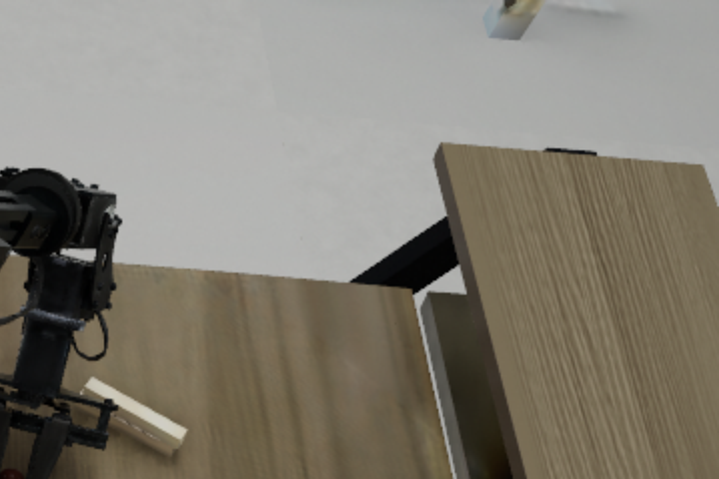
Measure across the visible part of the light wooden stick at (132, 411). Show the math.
Actual size ≈ 7.1 cm
Opposite edges: (84, 384), (183, 440)
Size in pixels = √((183 - 84)² + (440 - 384)²) = 114 px
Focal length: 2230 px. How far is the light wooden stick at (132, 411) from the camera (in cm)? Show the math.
Depth = focal length × actual size / size in pixels = 2230 × 7.1 / 114 = 138.9 cm
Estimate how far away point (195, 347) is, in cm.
145.1
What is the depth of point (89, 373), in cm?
142.0
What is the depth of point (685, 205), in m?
1.43
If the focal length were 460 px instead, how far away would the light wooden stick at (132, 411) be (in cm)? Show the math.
Depth = focal length × actual size / size in pixels = 460 × 7.1 / 114 = 28.6 cm
